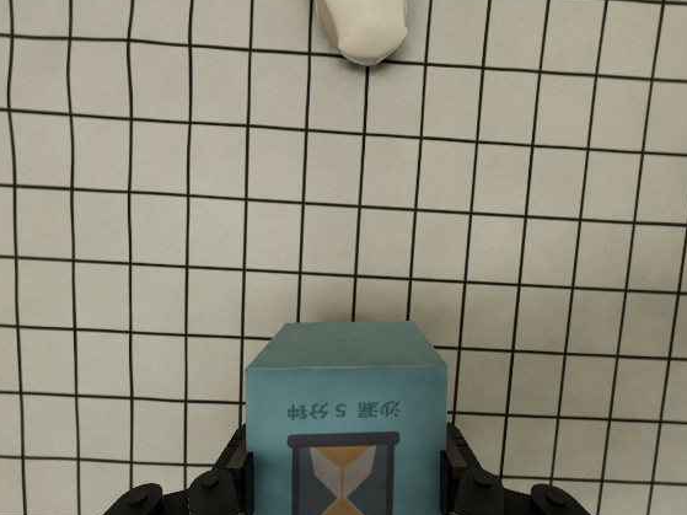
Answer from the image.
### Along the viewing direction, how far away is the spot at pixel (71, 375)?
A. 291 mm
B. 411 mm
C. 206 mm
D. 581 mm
C.

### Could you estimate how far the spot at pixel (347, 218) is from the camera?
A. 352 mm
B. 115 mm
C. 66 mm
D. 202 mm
D.

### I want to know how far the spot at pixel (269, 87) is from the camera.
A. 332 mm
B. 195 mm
B.

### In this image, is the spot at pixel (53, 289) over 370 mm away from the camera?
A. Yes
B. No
B.

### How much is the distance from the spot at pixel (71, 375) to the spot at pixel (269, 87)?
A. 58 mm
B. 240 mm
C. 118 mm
B.

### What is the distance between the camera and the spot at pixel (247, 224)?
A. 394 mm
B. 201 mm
B.

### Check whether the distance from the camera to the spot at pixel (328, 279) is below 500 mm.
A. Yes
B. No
A.

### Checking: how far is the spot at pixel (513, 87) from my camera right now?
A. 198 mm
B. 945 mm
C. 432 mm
A.

